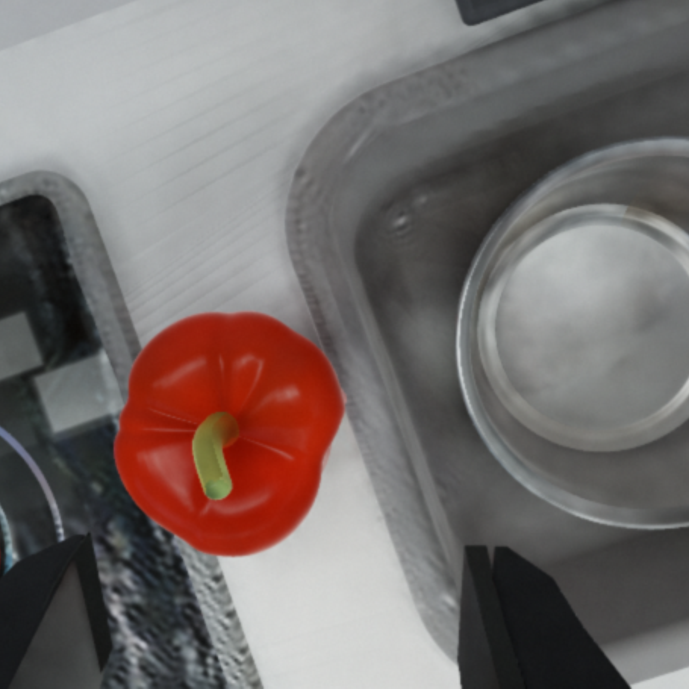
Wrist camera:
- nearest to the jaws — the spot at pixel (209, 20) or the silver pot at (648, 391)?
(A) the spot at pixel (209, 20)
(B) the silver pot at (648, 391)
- A
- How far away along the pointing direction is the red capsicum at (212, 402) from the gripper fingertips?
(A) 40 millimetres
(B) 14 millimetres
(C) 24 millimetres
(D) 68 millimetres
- A
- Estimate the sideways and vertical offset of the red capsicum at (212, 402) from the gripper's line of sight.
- 18 millimetres left, 10 millimetres up
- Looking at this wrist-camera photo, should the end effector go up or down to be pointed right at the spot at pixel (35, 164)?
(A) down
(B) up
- B
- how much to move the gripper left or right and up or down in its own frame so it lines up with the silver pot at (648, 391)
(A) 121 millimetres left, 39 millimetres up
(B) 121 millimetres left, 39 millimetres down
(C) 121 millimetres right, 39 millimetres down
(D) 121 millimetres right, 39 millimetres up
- C
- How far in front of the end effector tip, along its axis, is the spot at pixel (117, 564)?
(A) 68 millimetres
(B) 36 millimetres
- A
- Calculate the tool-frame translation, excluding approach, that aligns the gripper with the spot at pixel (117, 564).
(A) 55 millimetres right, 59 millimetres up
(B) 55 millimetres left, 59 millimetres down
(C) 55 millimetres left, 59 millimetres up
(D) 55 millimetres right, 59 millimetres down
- B
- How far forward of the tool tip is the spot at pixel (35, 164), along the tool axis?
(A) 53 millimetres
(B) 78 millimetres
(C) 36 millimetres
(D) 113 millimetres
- D
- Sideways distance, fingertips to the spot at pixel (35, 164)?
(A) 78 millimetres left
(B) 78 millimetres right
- A
